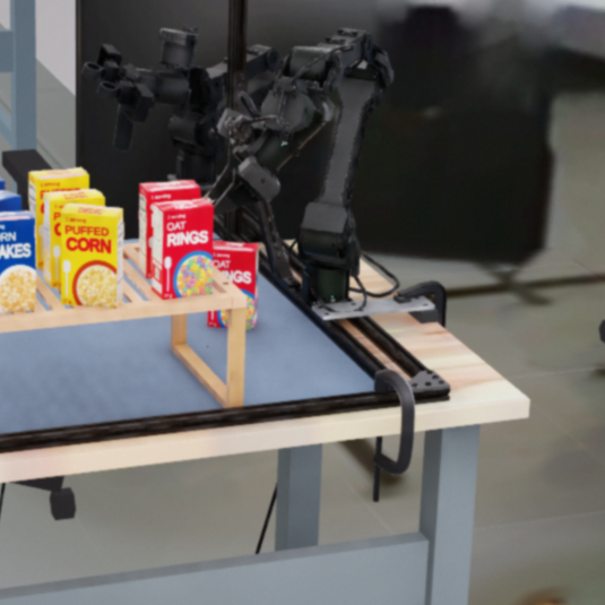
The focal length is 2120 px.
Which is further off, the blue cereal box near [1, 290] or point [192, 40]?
I think point [192, 40].

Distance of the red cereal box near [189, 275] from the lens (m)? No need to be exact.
Depth: 2.8 meters.

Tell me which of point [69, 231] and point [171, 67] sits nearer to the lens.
Point [69, 231] is closest.

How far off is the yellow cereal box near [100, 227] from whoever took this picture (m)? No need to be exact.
I'd say 2.7 meters.

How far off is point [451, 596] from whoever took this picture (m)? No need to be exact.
It's 3.1 meters away.

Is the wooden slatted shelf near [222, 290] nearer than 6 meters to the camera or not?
yes

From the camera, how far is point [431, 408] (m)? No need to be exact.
It's 2.9 meters away.

